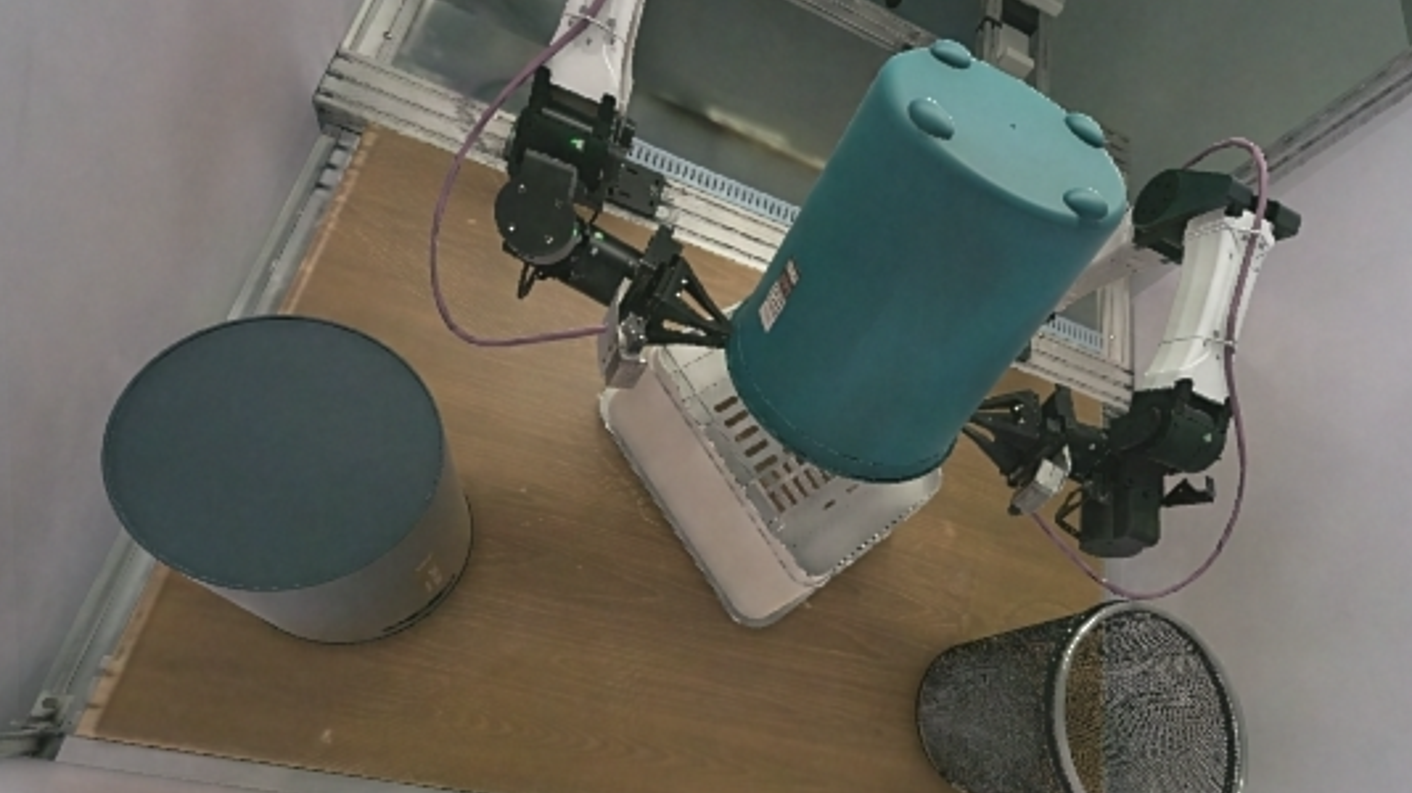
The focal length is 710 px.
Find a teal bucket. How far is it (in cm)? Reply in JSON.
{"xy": [942, 223], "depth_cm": 44.8}
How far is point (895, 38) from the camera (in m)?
1.228
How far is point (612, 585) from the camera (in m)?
0.805
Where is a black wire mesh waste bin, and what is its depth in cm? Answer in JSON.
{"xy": [1061, 781], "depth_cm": 63.7}
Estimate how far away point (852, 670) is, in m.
0.879
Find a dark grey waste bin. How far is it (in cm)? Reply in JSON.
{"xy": [215, 487], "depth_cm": 45.2}
